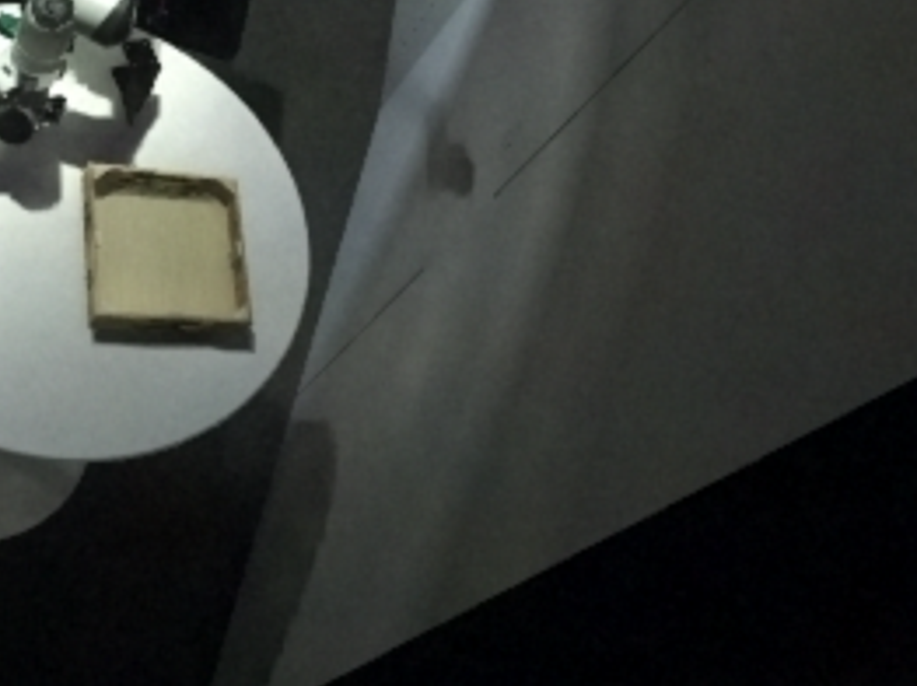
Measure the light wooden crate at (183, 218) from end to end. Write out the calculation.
Actual size ≈ 29.3 cm
Endpoints: (84, 245), (244, 252)
Size in pixels = sqrt((244 - 84)^2 + (252 - 245)^2) = 160 px
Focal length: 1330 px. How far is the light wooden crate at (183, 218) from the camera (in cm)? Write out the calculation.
Depth = focal length * actual size / size in pixels = 1330 * 29.3 / 160 = 243.6 cm
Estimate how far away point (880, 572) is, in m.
1.250
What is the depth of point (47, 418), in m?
2.181
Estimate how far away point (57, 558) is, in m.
3.159
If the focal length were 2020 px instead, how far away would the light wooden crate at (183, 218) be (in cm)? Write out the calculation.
Depth = focal length * actual size / size in pixels = 2020 * 29.3 / 160 = 369.9 cm
